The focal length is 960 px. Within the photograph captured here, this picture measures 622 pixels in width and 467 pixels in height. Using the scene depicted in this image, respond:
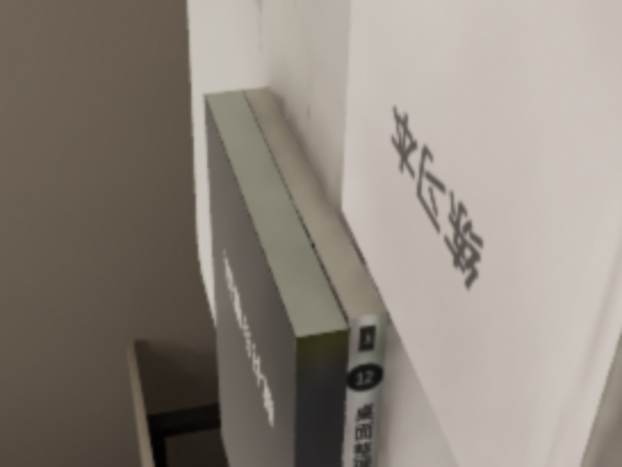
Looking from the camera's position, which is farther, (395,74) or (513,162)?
(395,74)

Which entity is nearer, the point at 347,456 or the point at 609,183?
the point at 609,183

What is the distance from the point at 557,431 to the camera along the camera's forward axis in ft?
0.601

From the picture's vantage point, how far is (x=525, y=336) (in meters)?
0.190

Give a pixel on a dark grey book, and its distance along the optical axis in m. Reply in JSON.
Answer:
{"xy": [290, 326], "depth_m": 0.343}

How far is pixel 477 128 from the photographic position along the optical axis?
0.648 feet

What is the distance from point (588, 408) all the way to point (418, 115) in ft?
0.290

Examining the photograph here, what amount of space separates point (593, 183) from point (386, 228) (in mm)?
120

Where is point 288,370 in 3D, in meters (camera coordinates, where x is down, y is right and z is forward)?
(0.051, -0.009, 0.360)

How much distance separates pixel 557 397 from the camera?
0.593 feet

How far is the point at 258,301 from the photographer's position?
1.325ft

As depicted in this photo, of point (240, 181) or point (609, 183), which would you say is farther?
point (240, 181)

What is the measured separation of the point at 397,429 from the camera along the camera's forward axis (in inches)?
14.09

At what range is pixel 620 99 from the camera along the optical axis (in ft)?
0.471

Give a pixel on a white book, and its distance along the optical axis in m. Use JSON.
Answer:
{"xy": [367, 301], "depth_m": 0.352}

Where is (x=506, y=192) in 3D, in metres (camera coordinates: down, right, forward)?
(-0.008, 0.038, 0.188)

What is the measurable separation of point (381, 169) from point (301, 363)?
0.102 meters

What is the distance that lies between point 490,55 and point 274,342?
0.705 ft

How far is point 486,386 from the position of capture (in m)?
0.215
